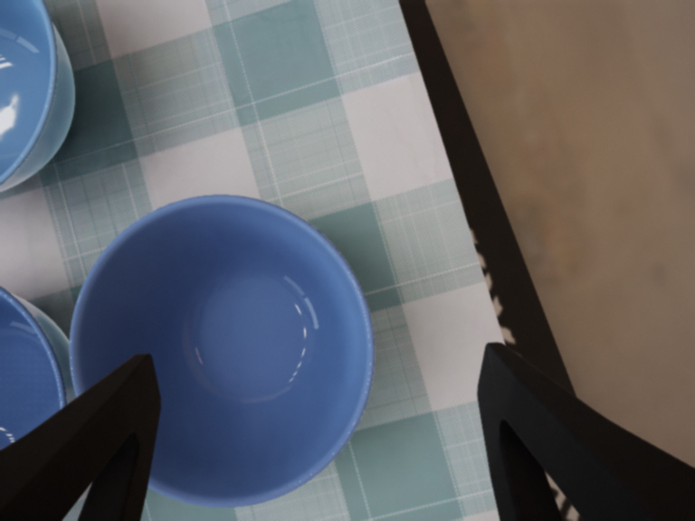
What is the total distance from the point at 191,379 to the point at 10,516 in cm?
33.6

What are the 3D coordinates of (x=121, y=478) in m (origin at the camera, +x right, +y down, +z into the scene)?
(-0.039, 0.038, 0.101)

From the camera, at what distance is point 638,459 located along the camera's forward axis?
0.070m

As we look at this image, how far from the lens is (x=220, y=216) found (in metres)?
0.335

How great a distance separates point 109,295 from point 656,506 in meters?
0.325

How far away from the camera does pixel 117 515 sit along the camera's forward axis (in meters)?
0.098

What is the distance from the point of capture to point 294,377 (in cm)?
39.2

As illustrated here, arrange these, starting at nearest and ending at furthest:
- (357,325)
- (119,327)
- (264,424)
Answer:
(357,325) < (119,327) < (264,424)

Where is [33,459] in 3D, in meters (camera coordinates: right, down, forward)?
(-0.040, 0.025, 0.074)

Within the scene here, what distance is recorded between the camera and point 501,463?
10.3cm

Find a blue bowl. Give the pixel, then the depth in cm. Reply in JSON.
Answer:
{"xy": [279, 321], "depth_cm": 39.6}

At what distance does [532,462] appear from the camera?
0.102 meters

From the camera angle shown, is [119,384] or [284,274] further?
[284,274]

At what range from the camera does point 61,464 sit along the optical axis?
0.076 m

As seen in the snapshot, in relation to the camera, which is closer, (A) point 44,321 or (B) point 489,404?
(B) point 489,404

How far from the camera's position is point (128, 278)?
13.61 inches

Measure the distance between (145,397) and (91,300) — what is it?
0.244m

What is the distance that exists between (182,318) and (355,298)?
0.141 metres
